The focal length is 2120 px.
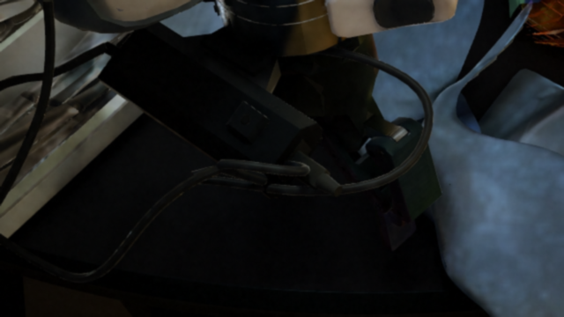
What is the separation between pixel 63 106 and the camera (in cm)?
132.7

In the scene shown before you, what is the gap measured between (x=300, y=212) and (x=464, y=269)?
0.393ft

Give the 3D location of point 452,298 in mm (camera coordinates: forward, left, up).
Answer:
(1228, -99, -81)

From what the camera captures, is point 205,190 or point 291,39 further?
point 205,190

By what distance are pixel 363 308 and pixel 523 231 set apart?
102mm

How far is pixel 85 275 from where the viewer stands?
3.718 feet

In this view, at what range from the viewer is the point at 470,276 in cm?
120.6

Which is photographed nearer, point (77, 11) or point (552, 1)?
point (77, 11)

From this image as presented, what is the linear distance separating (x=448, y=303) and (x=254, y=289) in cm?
11.3

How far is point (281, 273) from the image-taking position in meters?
1.23

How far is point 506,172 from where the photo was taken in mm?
1240

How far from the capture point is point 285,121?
3.535 feet

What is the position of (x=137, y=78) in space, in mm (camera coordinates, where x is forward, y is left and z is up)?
(1124, 77, 42)

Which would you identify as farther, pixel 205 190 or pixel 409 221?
pixel 205 190

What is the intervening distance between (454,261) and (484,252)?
18 millimetres

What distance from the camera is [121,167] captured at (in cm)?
130.6

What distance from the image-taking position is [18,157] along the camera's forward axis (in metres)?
1.02
